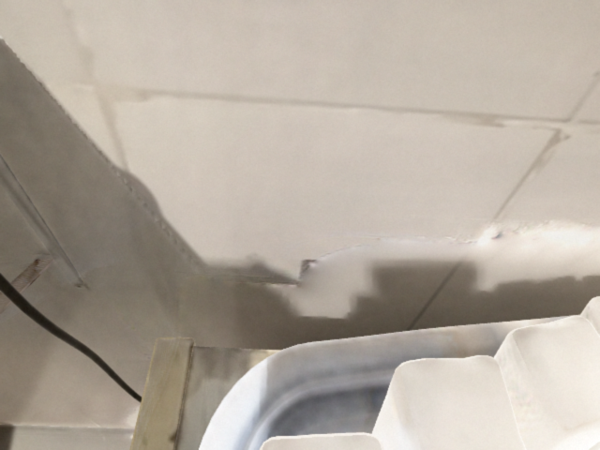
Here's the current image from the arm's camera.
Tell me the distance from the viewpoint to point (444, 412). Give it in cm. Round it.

Around 15 cm.

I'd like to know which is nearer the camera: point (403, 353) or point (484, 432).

Point (484, 432).

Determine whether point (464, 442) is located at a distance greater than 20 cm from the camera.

No.

